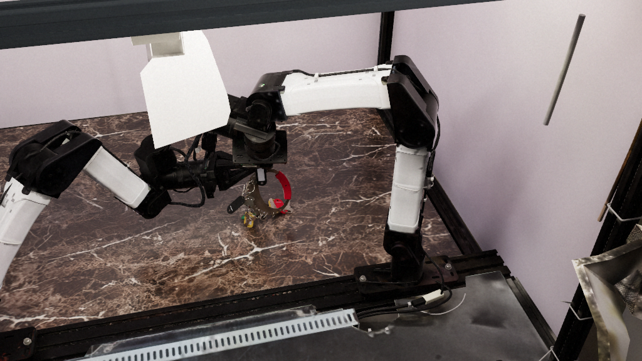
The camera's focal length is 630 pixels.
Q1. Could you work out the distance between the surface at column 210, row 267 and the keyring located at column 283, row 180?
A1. 0.23 m.

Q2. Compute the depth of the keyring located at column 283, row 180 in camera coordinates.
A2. 1.34 m.

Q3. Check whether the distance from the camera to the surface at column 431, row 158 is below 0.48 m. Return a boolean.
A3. False

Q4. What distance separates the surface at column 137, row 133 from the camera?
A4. 1.66 m.

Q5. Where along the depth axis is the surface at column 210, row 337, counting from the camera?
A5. 1.16 m.

